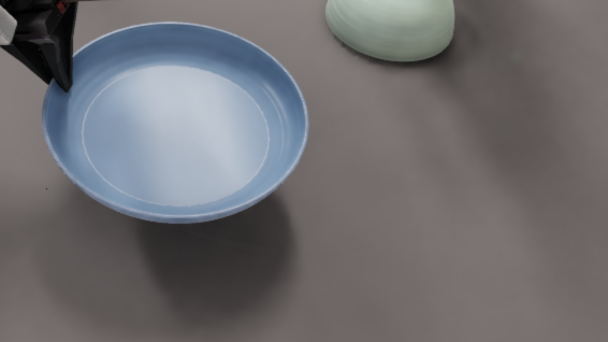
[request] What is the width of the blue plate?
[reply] 7.8 in
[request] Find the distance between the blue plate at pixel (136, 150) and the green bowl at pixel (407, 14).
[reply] 12.5 in
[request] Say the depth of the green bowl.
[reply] 29.4 in
